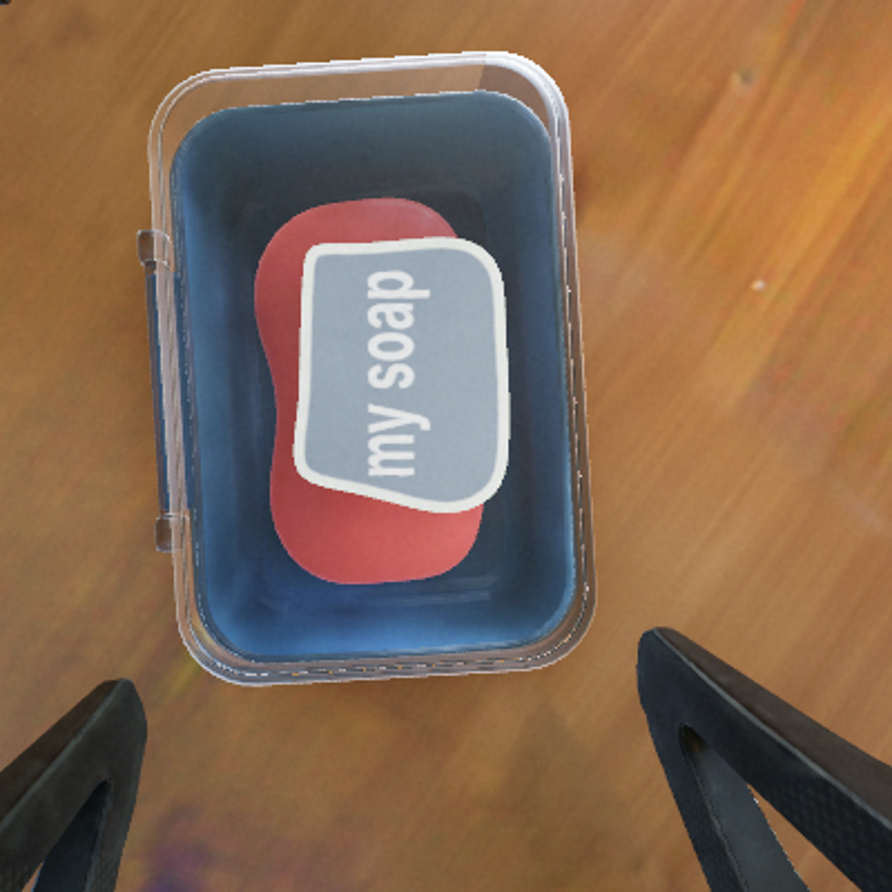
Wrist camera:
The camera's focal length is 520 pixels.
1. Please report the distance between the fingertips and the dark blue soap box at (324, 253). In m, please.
0.08 m
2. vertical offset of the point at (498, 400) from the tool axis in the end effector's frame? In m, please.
0.04 m up
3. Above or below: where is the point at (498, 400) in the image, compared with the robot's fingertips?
Above
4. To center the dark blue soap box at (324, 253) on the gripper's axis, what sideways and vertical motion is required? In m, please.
0.01 m to the left / 0.07 m up
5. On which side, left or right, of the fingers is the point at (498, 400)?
Right
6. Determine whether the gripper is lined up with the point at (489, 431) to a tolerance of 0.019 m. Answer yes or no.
No
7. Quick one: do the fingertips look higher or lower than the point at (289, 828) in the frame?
Higher
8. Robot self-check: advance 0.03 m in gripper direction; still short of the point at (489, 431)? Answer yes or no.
No
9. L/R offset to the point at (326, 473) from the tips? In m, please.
0.01 m to the left
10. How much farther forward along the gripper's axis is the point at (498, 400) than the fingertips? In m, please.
0.02 m
